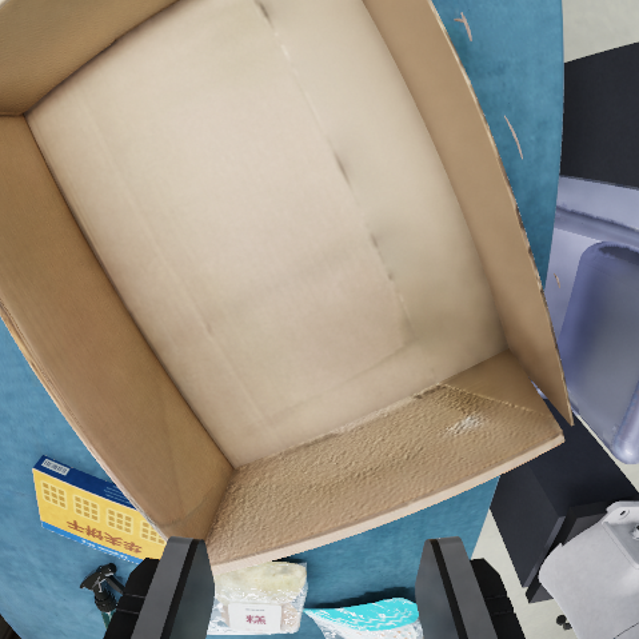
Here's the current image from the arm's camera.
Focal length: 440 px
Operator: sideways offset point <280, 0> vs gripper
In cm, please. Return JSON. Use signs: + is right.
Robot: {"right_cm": -2.4}
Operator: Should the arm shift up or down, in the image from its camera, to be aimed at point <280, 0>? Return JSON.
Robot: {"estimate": "up"}
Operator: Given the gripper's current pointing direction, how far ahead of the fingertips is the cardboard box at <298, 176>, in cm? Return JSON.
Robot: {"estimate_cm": 24.5}
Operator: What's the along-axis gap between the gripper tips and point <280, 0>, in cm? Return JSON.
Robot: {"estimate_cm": 24.0}
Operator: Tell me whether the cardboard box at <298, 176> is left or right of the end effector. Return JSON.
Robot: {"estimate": "left"}
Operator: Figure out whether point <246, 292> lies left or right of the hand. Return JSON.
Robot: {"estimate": "left"}
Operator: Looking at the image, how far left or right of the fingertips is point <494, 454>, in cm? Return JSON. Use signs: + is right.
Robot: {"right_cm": 11.1}
